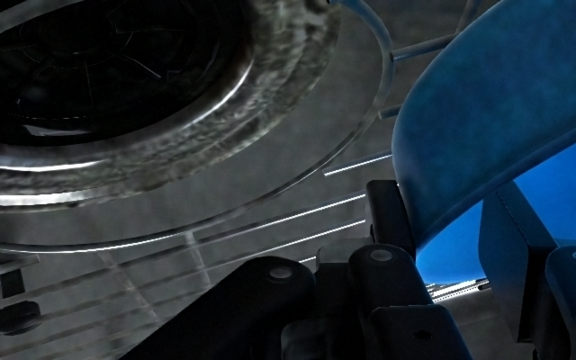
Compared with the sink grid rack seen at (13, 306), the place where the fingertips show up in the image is higher.
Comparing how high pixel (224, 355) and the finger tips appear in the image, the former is lower.
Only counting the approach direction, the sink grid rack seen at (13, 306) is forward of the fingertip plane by 42 mm.
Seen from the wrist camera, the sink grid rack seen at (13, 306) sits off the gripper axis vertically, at 57 mm down.
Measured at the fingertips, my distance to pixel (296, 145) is 78 mm.
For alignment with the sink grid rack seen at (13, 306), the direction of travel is left.
